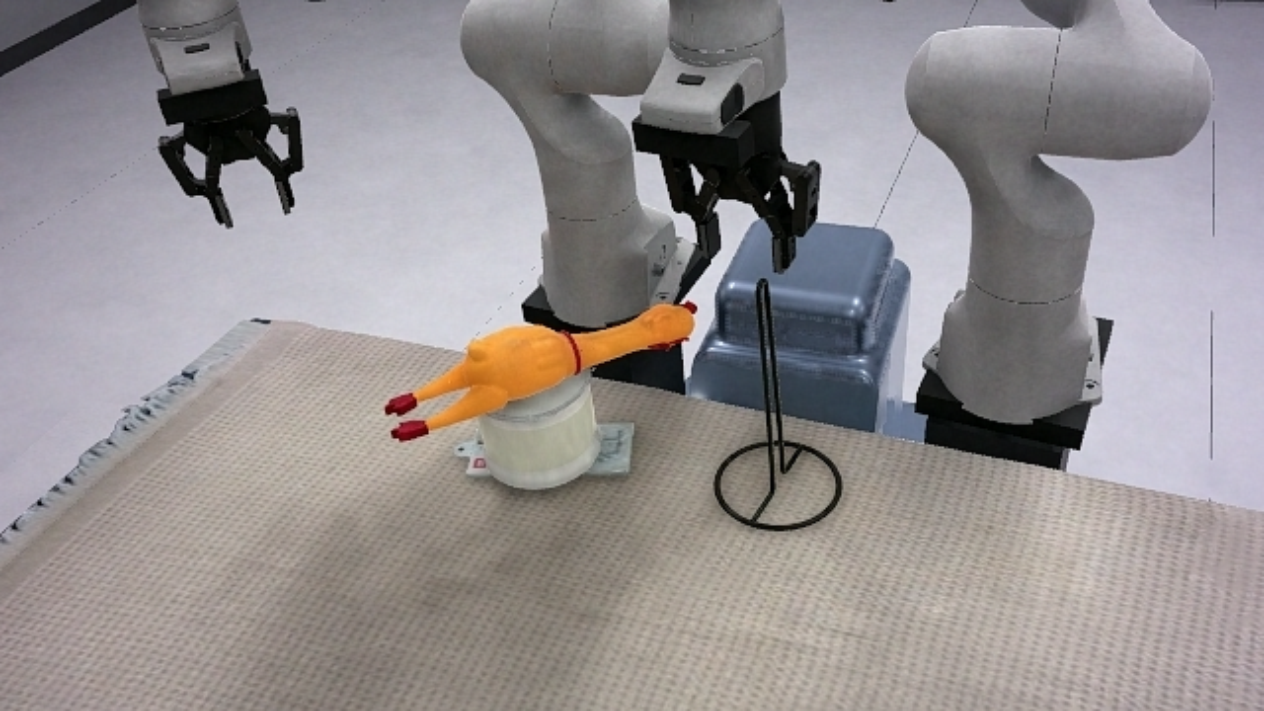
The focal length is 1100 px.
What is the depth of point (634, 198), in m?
1.294
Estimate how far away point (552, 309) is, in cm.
136.8
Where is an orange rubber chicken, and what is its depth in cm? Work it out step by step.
Position in the image: (522, 354)
Edge pixels: (385, 409), (692, 302)
Size in the image = √((692 - 385)² + (409 - 302)²) = 325 px
Actual size ≈ 33.2 cm
Distance = focal length · actual size / size in the image = 1100 · 33.2 / 325 = 112.4 cm
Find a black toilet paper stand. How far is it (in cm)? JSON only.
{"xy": [836, 473], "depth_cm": 112.1}
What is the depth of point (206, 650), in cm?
101.7
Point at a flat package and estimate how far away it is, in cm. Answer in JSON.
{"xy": [613, 447], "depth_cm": 118.0}
